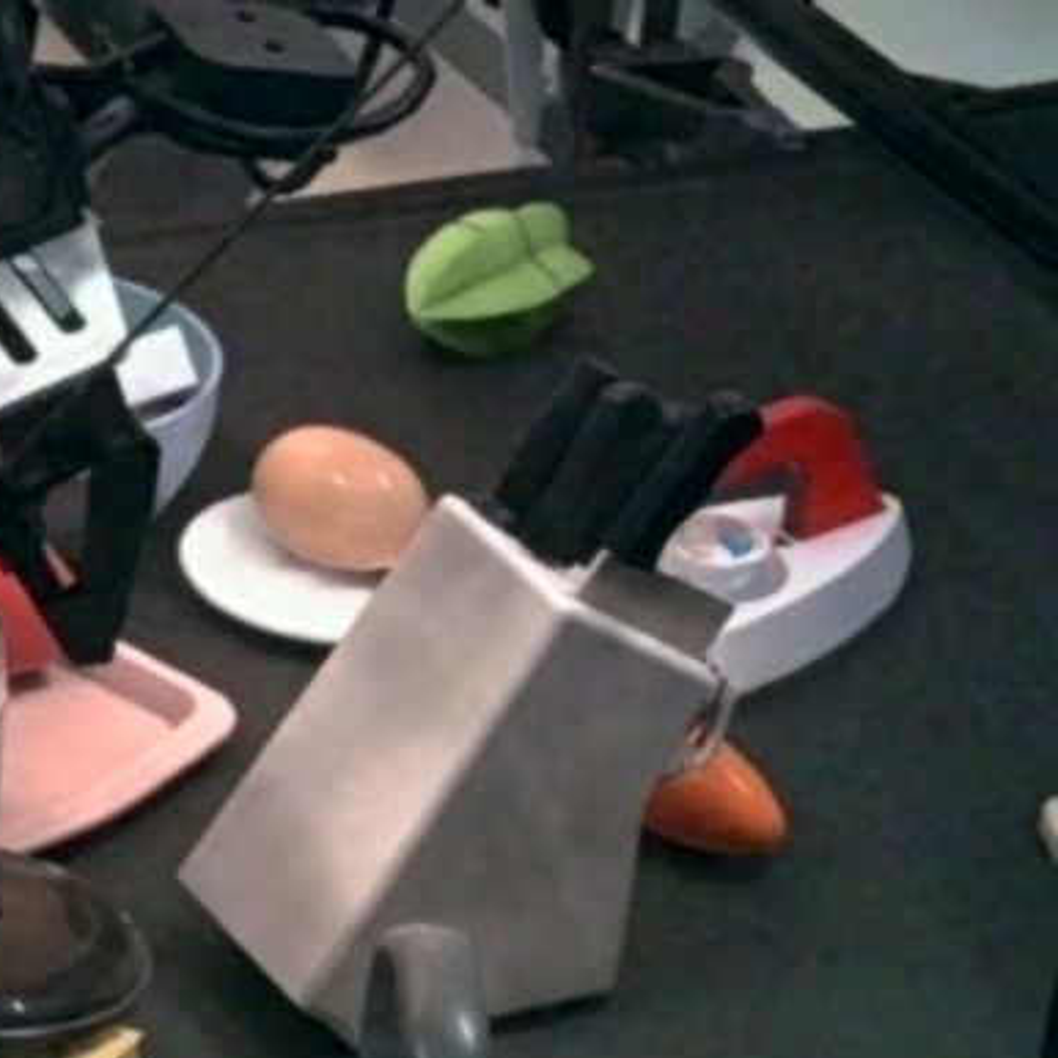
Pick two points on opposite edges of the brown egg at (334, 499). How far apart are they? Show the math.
Actual size ≈ 4.3 cm
Edges: (298, 554), (373, 441)
Apparent size = sqrt((373 - 298)^2 + (554 - 441)^2) = 136 px
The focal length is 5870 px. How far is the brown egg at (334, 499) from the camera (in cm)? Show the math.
Distance = focal length * actual size / apparent size = 5870 * 4.3 / 136 = 185.6 cm
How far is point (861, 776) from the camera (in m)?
1.795
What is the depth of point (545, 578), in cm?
160.3
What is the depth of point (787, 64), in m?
2.258
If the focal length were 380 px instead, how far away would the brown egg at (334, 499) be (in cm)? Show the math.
Distance = focal length * actual size / apparent size = 380 * 4.3 / 136 = 12.0 cm
